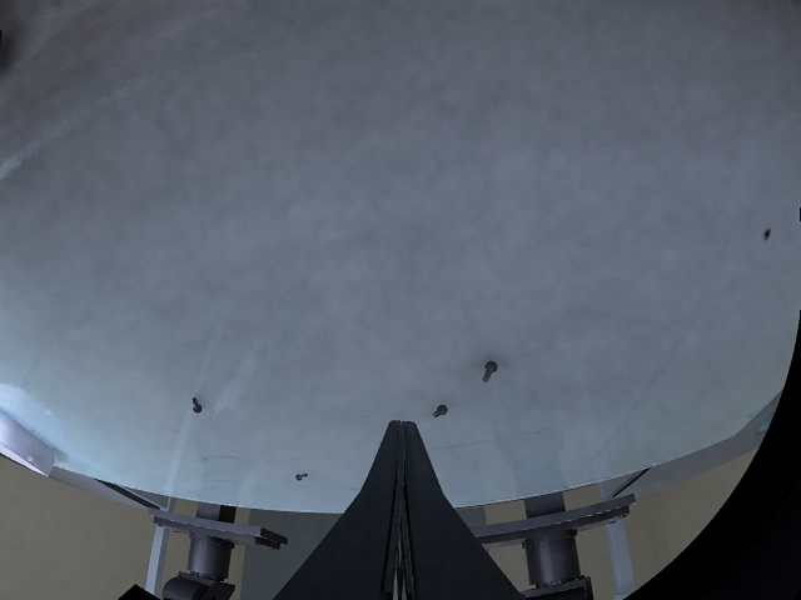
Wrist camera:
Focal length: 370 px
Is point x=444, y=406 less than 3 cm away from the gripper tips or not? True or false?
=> False.
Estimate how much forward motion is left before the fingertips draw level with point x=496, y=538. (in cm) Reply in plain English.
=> Close to 8.6 cm.
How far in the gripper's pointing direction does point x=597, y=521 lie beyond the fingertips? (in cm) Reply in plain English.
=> Estimated 7.8 cm.
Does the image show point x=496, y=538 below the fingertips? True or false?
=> True.
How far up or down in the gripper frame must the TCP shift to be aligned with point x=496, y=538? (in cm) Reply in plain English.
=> Shift 31.2 cm down to line up.
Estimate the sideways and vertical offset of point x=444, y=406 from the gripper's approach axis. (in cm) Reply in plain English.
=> Shift 1.8 cm right and 2.1 cm down.
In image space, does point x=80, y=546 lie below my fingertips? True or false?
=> True.
